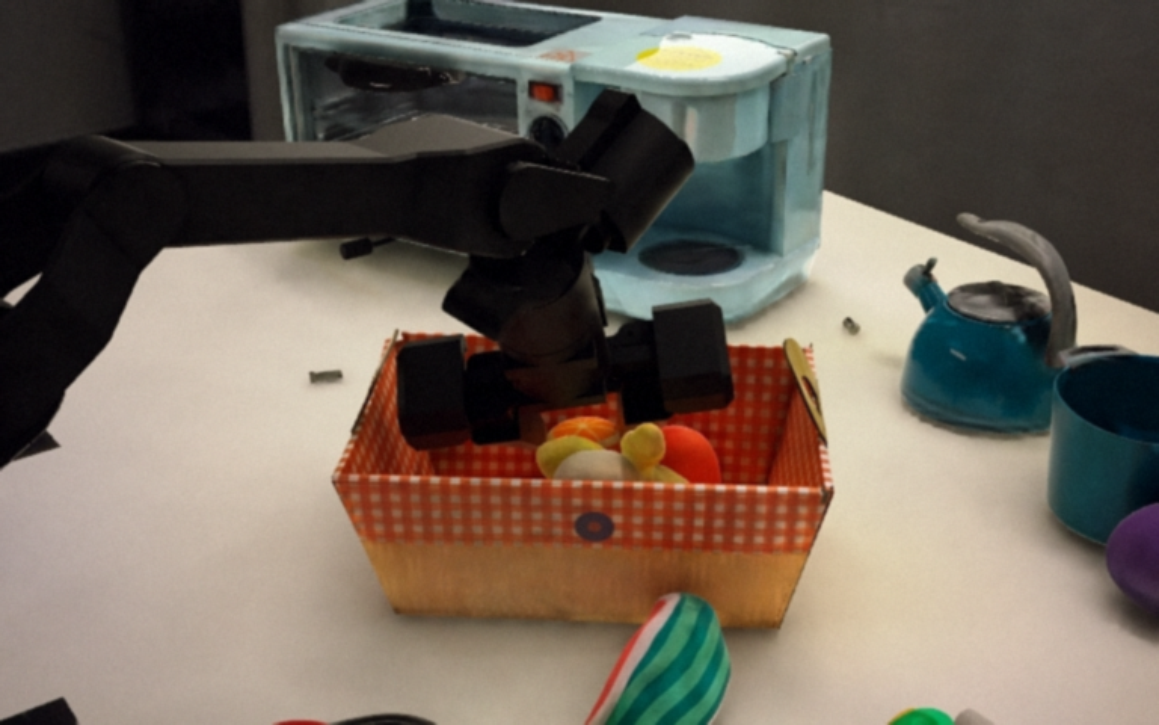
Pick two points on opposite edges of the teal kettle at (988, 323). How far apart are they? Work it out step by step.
Actual size ≈ 10.7 cm
Opposite edges: (922, 321), (1077, 326)
Apparent size = √((1077 − 922)² + (326 − 321)²) = 155 px
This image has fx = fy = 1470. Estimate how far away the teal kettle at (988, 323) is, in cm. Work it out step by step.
Distance from the camera = focal length × actual size / apparent size = 1470 × 10.7 / 155 = 101.5 cm
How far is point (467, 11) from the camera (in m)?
1.361
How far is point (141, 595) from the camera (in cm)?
84.6
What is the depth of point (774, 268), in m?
1.186
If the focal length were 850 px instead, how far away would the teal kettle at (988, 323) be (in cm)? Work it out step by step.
Distance from the camera = focal length × actual size / apparent size = 850 × 10.7 / 155 = 58.7 cm
